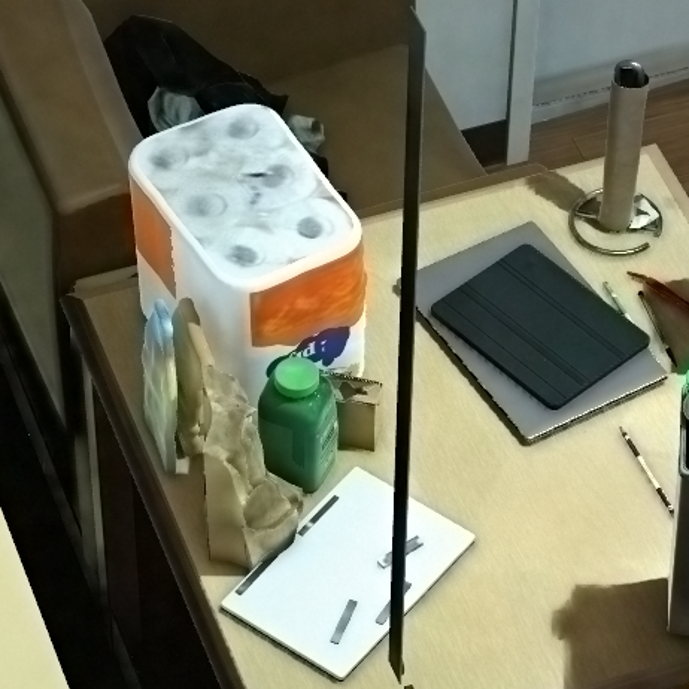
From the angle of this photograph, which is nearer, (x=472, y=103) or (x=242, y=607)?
(x=242, y=607)

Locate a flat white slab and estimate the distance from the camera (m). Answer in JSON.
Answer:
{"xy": [284, 600], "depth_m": 4.335}

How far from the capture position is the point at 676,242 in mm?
4790

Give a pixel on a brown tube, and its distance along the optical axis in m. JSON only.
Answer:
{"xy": [625, 120], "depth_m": 4.621}

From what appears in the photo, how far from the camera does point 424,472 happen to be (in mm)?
4498

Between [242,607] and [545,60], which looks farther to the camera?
[545,60]

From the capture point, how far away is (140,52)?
5.27 m

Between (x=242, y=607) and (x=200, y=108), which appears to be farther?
(x=200, y=108)

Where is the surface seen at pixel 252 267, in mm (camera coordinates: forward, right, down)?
(4347, -119, -100)

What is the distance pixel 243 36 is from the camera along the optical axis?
543.3cm

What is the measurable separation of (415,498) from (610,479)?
265 millimetres

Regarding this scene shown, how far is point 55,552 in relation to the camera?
5379mm

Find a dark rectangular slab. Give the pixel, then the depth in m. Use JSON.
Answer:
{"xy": [485, 309], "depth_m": 4.657}

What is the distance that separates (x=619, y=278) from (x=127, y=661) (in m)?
1.01

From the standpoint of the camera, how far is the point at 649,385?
180.65 inches

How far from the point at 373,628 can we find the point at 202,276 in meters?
0.51

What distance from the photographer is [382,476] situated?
14.739ft

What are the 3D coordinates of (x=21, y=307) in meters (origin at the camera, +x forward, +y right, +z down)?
(5.188, -0.502, -0.057)

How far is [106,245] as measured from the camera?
4.85 meters

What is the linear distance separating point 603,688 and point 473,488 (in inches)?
14.41
